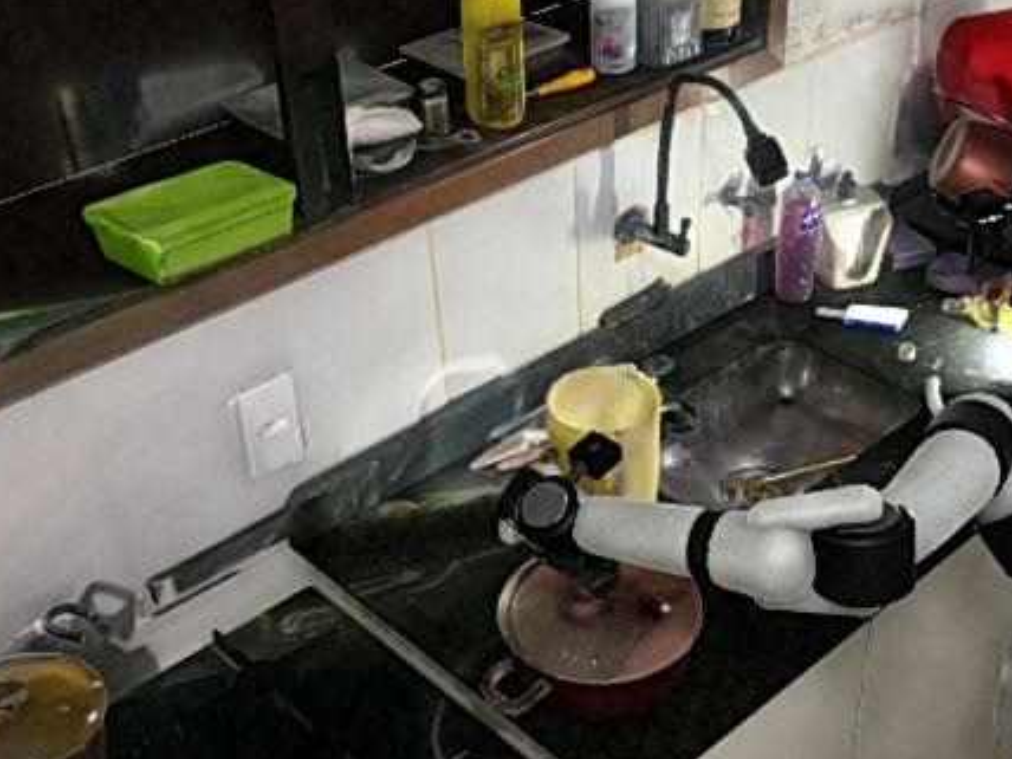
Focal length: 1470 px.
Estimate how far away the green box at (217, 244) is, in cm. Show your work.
Physical size ≈ 19.6 cm
Endpoints: (108, 259), (290, 235)
Size in the image = sqrt((290 - 108)^2 + (259 - 235)^2) = 184 px
Depth = focal length * physical size / size in the image = 1470 * 19.6 / 184 = 156.6 cm
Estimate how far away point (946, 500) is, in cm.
126.6
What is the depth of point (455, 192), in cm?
180.0
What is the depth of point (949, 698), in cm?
211.4
